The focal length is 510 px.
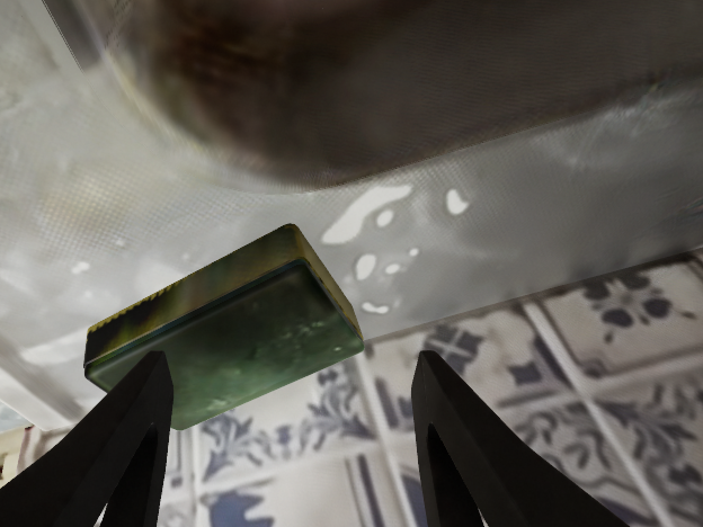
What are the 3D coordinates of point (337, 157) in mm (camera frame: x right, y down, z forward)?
(-7, -39, 197)

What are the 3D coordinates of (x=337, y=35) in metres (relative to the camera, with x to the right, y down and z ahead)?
(-0.009, -0.108, 0.253)

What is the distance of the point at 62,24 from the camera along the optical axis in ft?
0.436

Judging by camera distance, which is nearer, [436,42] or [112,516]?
[112,516]

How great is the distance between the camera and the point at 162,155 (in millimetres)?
166

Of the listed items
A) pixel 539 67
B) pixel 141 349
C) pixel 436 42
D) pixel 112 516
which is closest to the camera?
pixel 112 516

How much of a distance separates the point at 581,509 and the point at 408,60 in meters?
0.204

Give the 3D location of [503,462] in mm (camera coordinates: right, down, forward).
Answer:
(21, 28, 72)

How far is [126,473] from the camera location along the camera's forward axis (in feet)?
0.295

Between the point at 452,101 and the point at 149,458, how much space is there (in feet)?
0.563

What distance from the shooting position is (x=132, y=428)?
80mm

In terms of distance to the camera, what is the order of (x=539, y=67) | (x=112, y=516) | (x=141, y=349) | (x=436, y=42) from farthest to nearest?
(x=436, y=42) → (x=539, y=67) → (x=141, y=349) → (x=112, y=516)

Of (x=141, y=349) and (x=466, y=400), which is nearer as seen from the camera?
(x=466, y=400)

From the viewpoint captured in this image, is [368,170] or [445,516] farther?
[368,170]

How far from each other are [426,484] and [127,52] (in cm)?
16.3

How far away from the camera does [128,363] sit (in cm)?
19.2

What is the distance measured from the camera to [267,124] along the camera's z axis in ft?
0.690

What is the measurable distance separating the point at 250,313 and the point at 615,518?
0.147m

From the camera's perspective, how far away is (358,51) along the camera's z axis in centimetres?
24.2

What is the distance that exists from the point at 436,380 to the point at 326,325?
11.4 centimetres

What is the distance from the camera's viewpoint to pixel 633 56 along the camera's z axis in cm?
21.1

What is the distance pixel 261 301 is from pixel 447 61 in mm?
128

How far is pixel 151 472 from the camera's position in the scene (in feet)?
0.299
